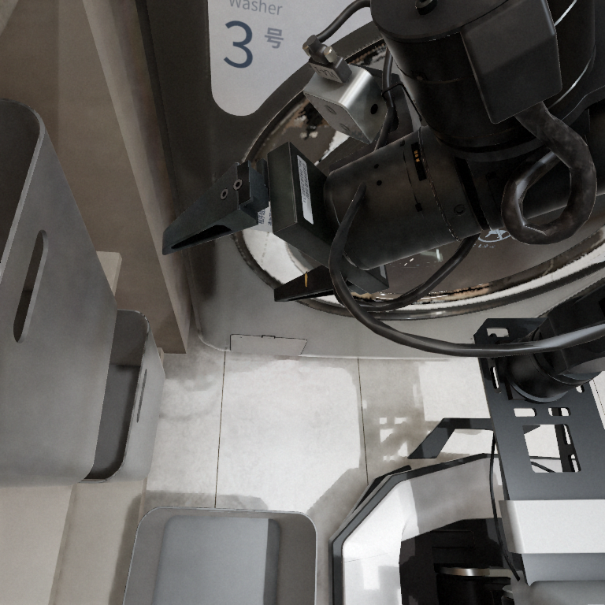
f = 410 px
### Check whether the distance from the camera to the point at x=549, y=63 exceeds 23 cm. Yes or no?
No

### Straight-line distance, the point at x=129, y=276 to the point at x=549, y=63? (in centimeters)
About 62.6 cm

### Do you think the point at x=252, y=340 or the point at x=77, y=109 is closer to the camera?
The point at x=77, y=109

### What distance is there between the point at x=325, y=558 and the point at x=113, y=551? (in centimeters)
About 41.1 cm

